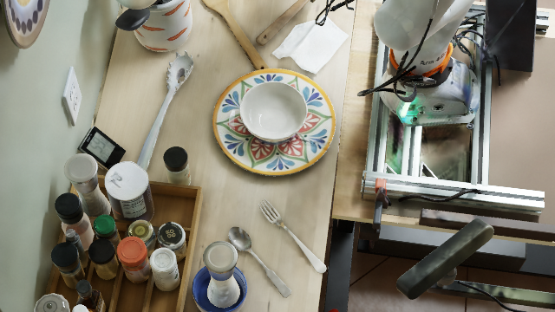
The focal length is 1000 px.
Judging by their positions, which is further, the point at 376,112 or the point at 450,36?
the point at 376,112

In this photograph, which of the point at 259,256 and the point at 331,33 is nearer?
the point at 259,256

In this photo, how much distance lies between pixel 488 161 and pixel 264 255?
0.53 metres

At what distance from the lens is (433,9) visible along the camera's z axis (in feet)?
5.77

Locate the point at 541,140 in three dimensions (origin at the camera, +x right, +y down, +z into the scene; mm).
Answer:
(587, -34, 2224)

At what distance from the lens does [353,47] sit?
2.35m

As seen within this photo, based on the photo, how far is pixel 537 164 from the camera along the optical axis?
7.207ft

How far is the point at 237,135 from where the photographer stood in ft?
7.07

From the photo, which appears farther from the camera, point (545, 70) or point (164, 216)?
point (545, 70)

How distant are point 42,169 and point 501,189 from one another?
95.4 cm

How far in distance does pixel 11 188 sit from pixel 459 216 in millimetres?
928

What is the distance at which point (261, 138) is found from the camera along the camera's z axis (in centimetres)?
210.3

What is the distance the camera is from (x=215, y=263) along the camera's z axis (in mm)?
1820

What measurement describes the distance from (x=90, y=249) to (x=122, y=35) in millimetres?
585

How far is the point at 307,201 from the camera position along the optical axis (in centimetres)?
209.5

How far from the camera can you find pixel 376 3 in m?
2.40

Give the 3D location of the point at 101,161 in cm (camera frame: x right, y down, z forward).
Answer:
(-36.7, 1.2, 208.9)
